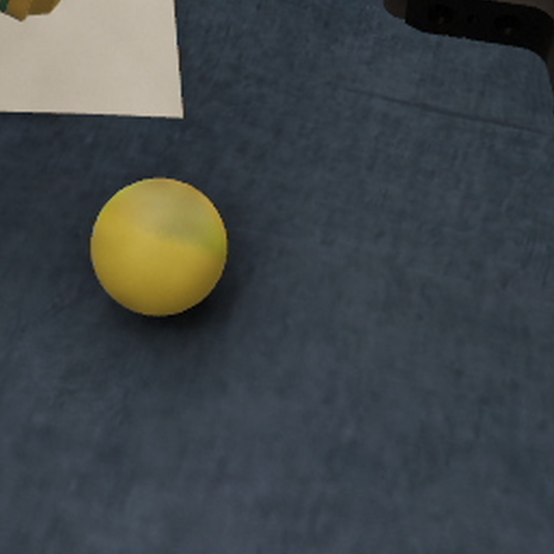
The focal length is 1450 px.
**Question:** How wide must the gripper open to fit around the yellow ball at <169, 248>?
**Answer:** Somewhere near 0.049 meters.

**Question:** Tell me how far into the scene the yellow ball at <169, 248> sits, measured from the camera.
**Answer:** I'd say 0.507 meters.

